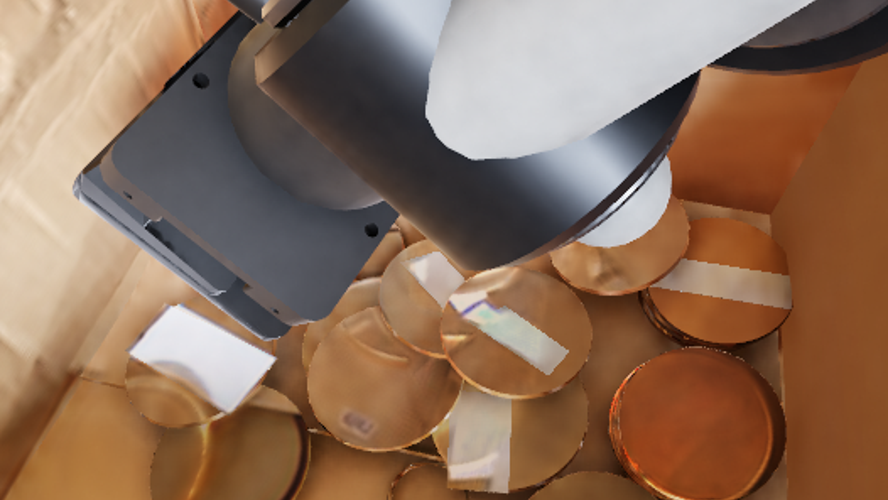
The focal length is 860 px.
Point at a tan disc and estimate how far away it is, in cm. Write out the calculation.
Location: (397, 397)
Edge pixels: (337, 439), (409, 348)
Apparent size = √((409 − 337)² + (439 − 348)²) = 116 px
Real size ≈ 3.6 cm
Distance from the camera = focal length × real size / apparent size = 860 × 3.6 / 116 = 26.7 cm
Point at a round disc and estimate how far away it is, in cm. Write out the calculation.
Location: (740, 293)
Edge pixels: (682, 257), (783, 322)
Apparent size = √((783 − 682)² + (322 − 257)²) = 120 px
Real size ≈ 4.0 cm
Distance from the camera = focal length × real size / apparent size = 860 × 4.0 / 120 = 28.7 cm
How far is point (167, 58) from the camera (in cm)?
29.2
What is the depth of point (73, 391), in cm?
28.7
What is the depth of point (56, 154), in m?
0.252
